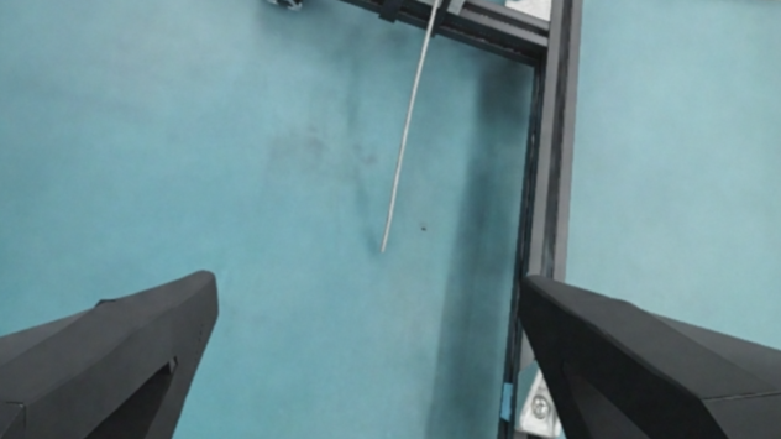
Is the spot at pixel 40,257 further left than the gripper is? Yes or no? yes
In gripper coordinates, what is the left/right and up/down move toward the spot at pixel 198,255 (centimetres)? 8.5 cm to the left, 11.7 cm down
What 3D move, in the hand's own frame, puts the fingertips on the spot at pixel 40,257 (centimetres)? 15.3 cm to the left, 10.7 cm down, 18.1 cm forward
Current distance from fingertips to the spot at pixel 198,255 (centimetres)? 24.6 cm
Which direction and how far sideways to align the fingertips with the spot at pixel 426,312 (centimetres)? 2.7 cm to the right
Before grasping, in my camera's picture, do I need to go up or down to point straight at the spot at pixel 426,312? down
